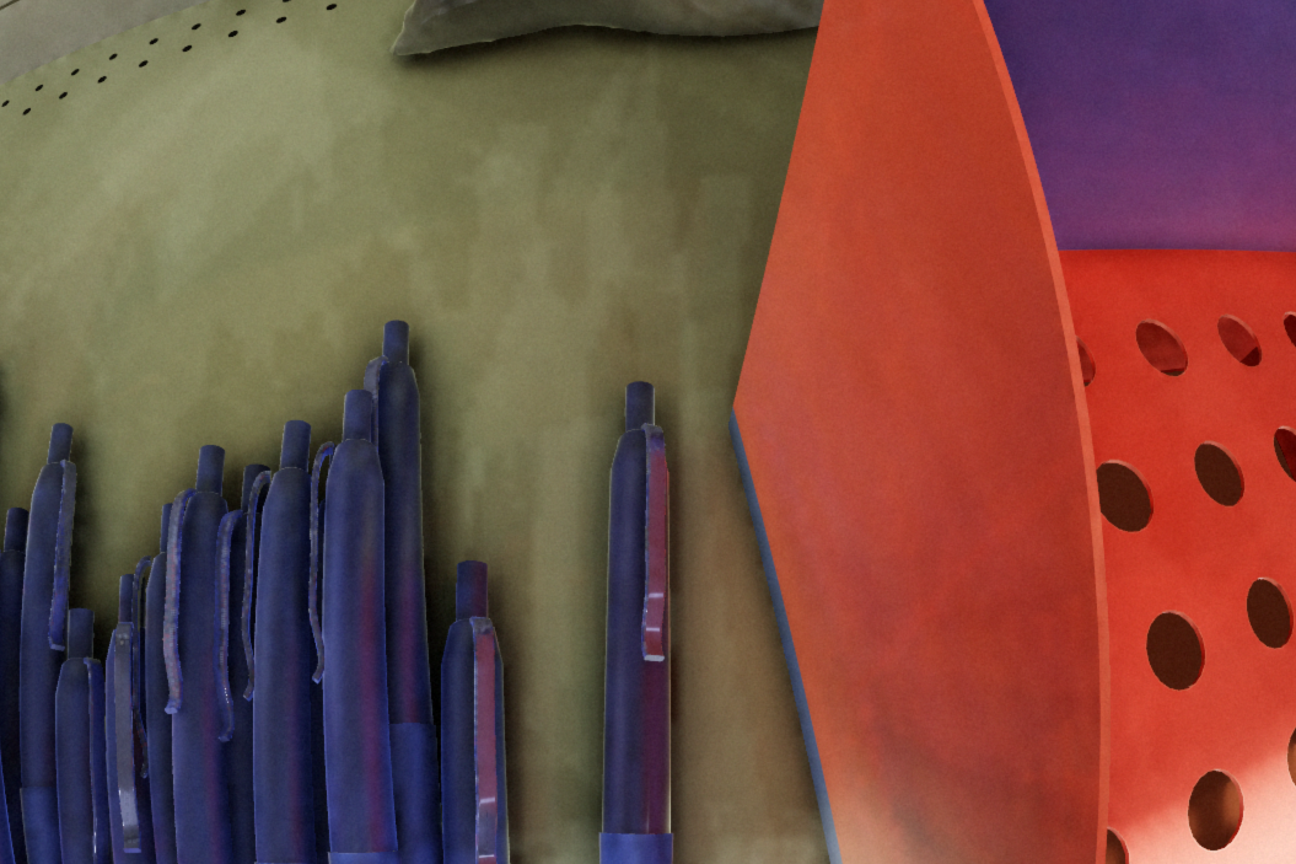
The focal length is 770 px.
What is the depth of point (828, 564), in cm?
10.7
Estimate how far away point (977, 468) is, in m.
0.06
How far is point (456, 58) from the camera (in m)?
0.21
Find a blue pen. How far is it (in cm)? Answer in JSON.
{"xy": [638, 763], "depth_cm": 12.3}
